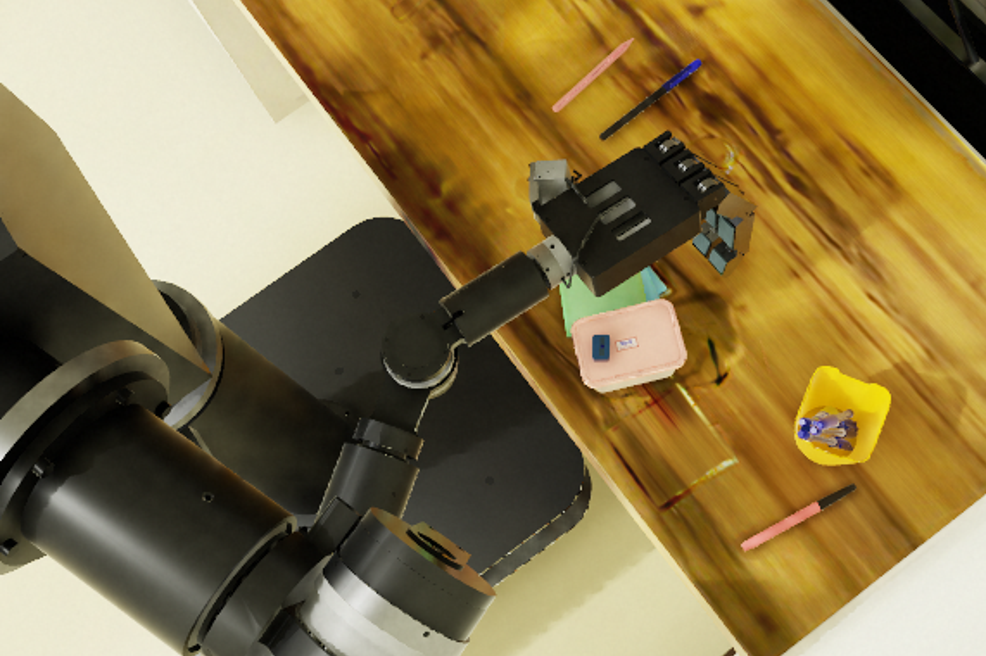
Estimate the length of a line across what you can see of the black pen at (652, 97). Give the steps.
Actual size ≈ 15.4 cm
Endpoints: (599, 138), (701, 61)
Size in pixels = √((701 − 599)² + (138 − 61)²) = 128 px
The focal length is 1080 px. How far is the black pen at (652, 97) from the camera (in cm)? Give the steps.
Depth = focal length × actual size ÷ size in pixels = 1080 × 15.4 ÷ 128 = 129.9 cm
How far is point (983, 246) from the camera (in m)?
1.183
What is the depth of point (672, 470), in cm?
114.1
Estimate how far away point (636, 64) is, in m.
1.289
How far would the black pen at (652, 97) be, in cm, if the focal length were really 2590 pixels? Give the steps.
Depth = focal length × actual size ÷ size in pixels = 2590 × 15.4 ÷ 128 = 311.6 cm
